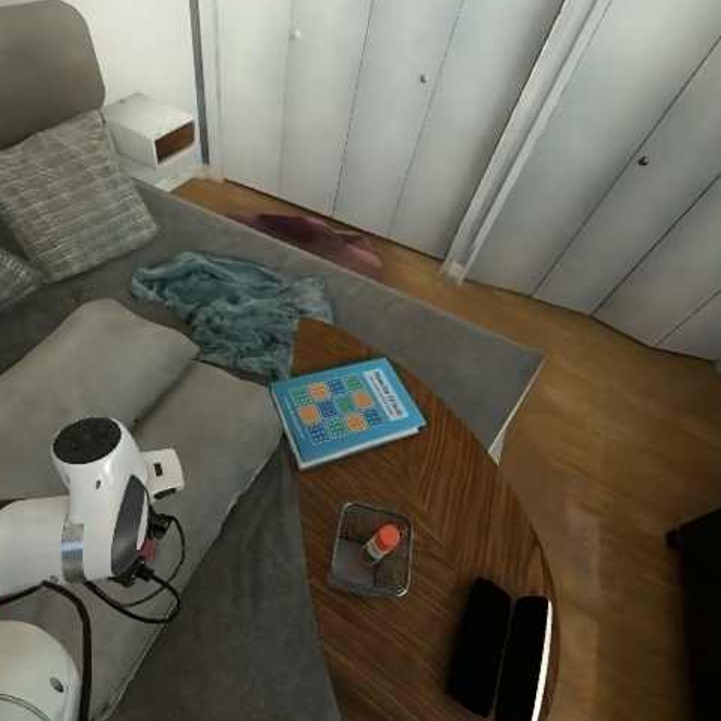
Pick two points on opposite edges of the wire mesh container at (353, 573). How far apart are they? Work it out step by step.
Physical span: about 11.2 cm
Opposite edges: (364, 596), (381, 507)
Apparent span = sqrt((381 - 364)^2 + (596 - 507)^2) = 91 px
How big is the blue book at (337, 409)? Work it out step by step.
Physical span: about 23.8 cm
Opposite edges: (283, 428), (404, 387)
Apparent span = sqrt((404 - 283)^2 + (428 - 387)^2) = 128 px
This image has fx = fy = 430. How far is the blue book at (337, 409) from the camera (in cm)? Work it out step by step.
Depth = focal length * physical span / apparent span = 430 * 23.8 / 128 = 80.0 cm
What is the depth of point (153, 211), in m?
1.741
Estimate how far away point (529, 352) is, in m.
1.683
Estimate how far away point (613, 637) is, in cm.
155.4
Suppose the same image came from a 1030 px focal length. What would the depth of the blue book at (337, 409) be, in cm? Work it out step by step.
Depth = focal length * physical span / apparent span = 1030 * 23.8 / 128 = 191.5 cm
